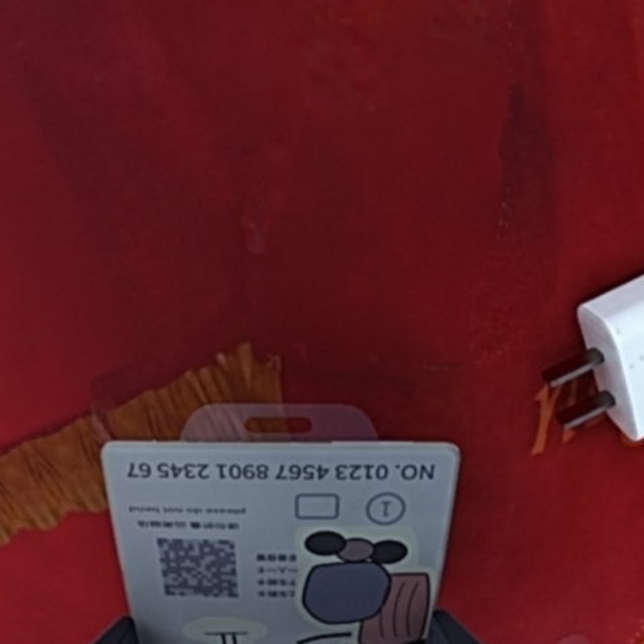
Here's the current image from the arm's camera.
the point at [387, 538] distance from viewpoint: 10.0 centimetres.
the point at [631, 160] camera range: 14.1 centimetres.
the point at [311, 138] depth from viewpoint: 13.6 centimetres.
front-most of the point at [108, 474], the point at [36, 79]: The point at [108, 474].
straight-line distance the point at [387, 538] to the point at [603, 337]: 7.4 centimetres.
